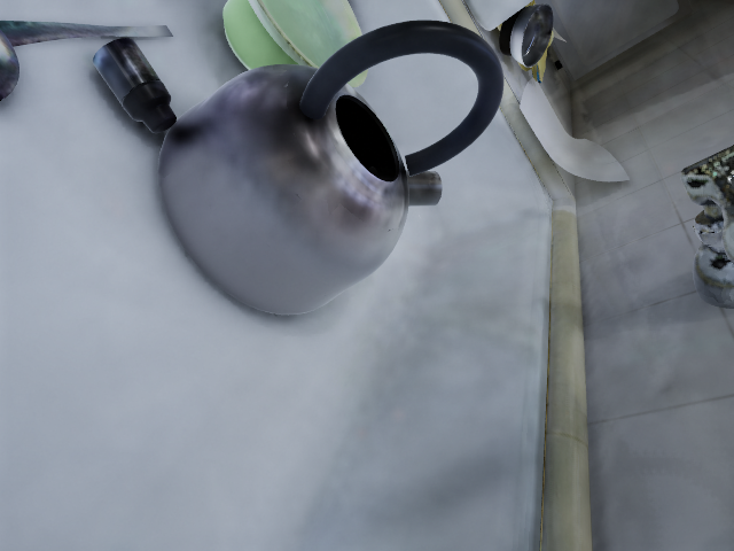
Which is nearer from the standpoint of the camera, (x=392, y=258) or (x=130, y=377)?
(x=130, y=377)

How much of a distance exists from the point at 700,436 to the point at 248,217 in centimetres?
29.7

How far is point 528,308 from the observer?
1.400 ft

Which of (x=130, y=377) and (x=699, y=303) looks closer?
(x=130, y=377)

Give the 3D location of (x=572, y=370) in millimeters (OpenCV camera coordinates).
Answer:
(154, 71, 361)

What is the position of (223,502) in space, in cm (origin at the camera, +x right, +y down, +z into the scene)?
(-8.8, 13.8, 29.6)

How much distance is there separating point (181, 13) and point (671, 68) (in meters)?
0.813

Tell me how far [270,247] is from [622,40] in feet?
3.428

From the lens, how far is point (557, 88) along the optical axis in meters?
0.976

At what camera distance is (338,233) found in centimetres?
32.6

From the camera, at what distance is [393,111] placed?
604mm

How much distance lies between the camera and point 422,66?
1.876 feet

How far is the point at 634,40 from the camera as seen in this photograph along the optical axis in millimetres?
1026

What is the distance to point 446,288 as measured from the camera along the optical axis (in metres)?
0.509

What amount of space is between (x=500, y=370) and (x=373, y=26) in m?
0.421

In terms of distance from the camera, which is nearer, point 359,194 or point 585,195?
point 359,194

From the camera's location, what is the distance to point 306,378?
15.34 inches
